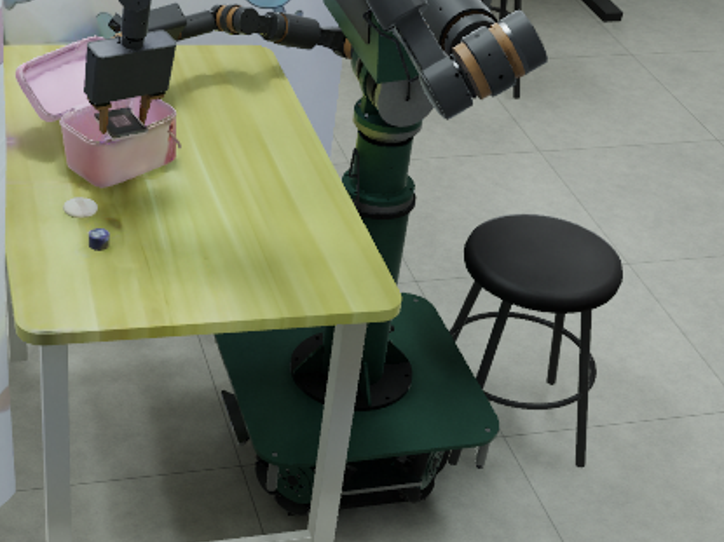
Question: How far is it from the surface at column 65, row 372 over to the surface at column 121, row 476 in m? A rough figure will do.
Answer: 0.8

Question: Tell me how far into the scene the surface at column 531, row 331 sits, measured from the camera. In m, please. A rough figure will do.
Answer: 3.3

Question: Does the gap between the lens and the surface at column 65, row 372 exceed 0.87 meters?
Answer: Yes.

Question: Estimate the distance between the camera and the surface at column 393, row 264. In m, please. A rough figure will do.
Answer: 2.5

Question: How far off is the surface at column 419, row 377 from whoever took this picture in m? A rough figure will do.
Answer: 2.7

